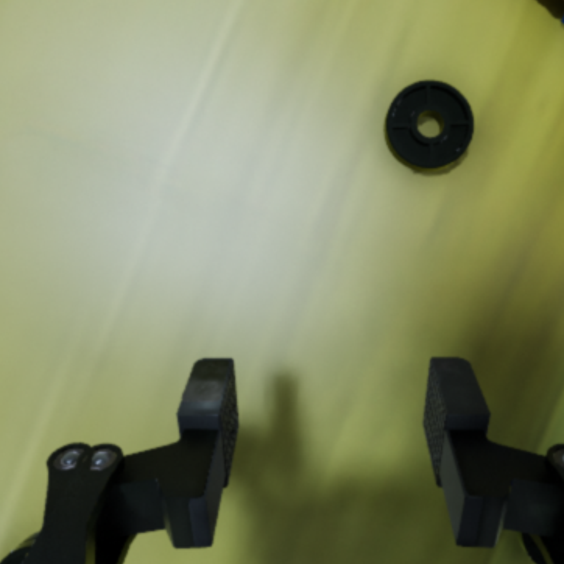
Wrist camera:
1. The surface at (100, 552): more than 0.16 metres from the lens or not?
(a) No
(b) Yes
(a)
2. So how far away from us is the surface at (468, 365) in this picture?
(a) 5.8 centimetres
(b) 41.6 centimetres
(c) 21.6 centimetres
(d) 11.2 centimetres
(d)
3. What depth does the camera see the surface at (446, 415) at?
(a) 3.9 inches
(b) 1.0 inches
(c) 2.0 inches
(a)
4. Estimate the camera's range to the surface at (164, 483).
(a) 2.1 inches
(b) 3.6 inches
(b)
